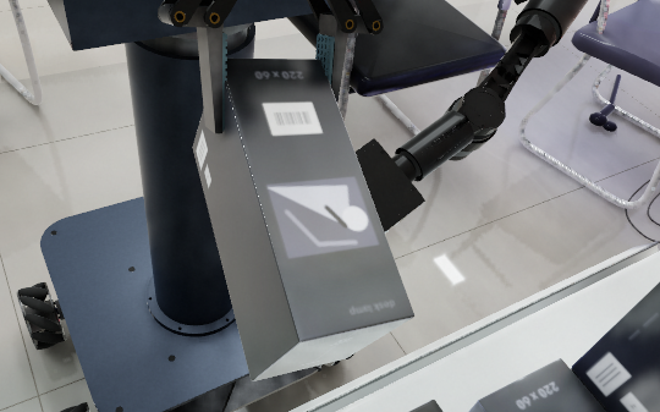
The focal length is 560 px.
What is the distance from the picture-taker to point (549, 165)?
1998 mm

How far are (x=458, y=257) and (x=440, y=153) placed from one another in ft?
3.362

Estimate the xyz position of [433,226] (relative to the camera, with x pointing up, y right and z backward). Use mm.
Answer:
(-64, 310, -1697)

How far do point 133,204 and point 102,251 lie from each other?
141 millimetres

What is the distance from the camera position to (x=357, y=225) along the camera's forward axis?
334mm

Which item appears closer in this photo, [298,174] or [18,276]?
[298,174]

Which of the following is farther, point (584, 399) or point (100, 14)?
point (100, 14)

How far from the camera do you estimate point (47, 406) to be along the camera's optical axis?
1.137m

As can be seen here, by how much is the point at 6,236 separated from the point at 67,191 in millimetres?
209

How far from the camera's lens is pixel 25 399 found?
1.140 metres

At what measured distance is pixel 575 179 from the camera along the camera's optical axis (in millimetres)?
1958

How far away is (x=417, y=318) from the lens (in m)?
1.454

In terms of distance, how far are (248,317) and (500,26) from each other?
1.417 m

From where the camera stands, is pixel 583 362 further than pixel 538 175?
No

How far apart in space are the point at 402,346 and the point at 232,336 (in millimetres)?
519

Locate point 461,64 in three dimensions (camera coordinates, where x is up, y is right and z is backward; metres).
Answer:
(0.359, 0.334, -1.465)

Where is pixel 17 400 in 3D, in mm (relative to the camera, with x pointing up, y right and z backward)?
(-411, -661, -1135)

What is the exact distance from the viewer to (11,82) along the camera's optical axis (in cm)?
181.1

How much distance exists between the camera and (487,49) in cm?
152.0

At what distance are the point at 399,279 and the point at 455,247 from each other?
4.487 ft

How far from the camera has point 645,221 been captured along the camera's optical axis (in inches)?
73.74

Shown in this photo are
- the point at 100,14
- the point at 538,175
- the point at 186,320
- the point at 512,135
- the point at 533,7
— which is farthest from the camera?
the point at 512,135

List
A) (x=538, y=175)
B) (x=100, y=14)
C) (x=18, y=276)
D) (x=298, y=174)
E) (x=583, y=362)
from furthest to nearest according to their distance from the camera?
(x=538, y=175), (x=18, y=276), (x=100, y=14), (x=583, y=362), (x=298, y=174)
